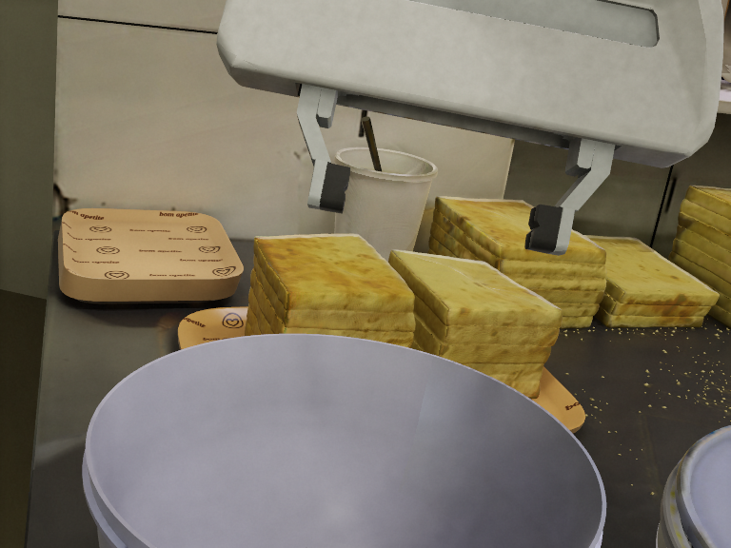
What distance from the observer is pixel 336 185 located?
0.37 meters

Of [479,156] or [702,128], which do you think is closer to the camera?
[702,128]

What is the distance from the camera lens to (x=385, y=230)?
101.9 cm

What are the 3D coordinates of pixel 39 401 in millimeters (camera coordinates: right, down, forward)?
(-248, 97, 705)

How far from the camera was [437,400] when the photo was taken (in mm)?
576

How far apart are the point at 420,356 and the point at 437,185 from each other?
591 mm

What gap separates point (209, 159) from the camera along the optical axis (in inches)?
42.25

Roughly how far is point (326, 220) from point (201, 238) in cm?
17.1

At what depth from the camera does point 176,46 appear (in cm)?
101.9

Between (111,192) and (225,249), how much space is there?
0.17 metres

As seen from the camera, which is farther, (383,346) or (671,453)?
(671,453)

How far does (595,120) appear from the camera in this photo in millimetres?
365

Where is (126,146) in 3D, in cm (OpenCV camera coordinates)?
(-27.0, -14.4, 104.8)

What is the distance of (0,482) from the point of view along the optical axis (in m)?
1.86

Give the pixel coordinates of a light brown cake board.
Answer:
(207, 258)

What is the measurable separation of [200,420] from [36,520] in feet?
0.41

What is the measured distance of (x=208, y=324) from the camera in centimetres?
85.7
